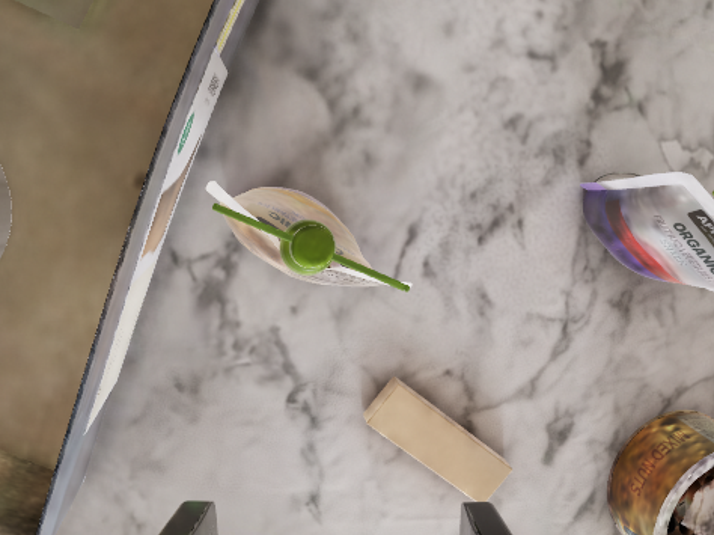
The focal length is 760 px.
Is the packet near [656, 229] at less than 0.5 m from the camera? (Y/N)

Y

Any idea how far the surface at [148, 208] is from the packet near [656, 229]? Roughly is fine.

0.21 m

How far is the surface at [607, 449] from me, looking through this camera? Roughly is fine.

0.39 m

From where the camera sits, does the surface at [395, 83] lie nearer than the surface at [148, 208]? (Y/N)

N

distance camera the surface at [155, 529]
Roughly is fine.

0.36 m

